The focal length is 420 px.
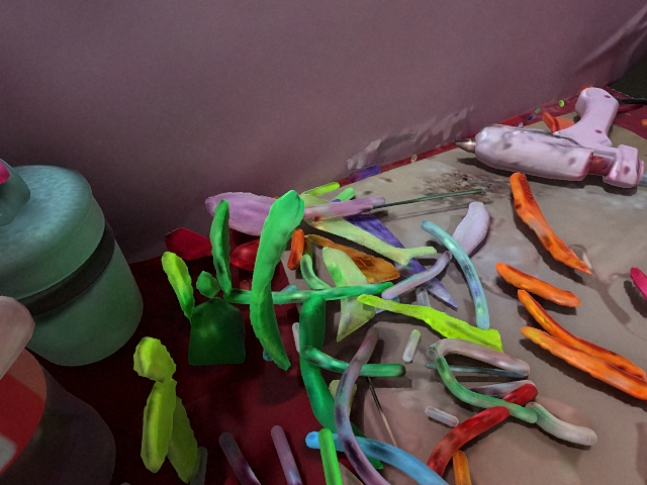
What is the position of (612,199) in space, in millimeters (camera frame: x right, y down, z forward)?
(196, -29, 286)

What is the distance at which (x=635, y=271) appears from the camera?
0.222m

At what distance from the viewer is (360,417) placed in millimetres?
194

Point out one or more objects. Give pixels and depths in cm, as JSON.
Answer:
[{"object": "pale green petal", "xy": [365, 239], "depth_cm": 25.4}, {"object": "pink glue gun", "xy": [571, 149], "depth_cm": 28.3}, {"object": "green plant", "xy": [217, 335], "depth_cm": 19.1}, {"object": "pale lilac petal", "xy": [478, 221], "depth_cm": 26.1}, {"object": "lidded container", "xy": [72, 329], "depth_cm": 19.1}]

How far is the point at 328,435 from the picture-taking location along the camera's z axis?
0.146 metres

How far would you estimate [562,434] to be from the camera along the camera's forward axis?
0.567 feet

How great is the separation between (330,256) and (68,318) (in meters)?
0.130

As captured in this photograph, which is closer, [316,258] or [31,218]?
[31,218]

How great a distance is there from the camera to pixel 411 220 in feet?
0.922

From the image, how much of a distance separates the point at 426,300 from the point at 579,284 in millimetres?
90

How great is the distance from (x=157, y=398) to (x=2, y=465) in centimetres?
4.6

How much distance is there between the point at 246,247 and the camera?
0.846 ft

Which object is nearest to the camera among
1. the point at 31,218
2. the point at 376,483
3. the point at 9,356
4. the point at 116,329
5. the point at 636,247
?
the point at 9,356

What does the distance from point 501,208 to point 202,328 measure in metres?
0.209

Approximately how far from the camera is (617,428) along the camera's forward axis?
185mm

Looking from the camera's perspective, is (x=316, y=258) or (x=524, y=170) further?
(x=524, y=170)

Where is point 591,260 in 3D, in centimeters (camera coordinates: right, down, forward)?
(15.9, 1.0, 25.0)

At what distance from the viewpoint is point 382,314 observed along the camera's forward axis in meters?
0.232
